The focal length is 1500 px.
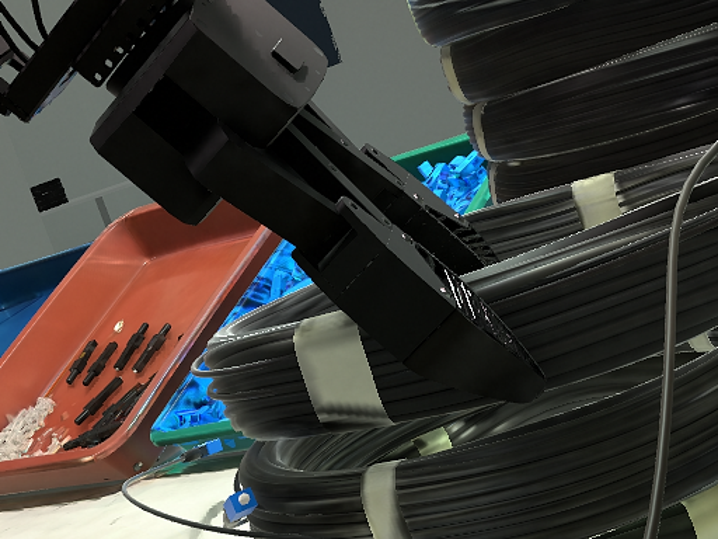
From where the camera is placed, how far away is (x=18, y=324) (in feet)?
5.047

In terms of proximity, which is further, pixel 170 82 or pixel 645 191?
pixel 645 191

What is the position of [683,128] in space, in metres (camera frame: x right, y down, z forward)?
(0.159, -0.069, 0.734)

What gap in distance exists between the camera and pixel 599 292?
0.513 metres

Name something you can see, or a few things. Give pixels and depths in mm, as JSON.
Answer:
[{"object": "black connector", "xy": [90, 407], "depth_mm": 1254}, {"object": "ring", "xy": [582, 104], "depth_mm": 736}]

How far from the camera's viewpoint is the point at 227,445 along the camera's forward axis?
3.532 feet

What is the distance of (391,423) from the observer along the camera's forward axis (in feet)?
1.761

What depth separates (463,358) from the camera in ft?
1.608

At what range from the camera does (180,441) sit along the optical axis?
1072 millimetres

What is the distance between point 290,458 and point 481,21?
0.831 ft

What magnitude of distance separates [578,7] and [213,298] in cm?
52.2

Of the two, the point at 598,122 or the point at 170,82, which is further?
the point at 598,122

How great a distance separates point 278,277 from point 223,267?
0.546 ft

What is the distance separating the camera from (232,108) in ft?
1.538

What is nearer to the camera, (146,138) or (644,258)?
(146,138)

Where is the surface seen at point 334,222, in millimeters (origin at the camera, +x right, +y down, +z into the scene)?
(-8, -15, 483)

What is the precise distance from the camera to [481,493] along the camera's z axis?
0.526m

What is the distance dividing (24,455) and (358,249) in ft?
2.816
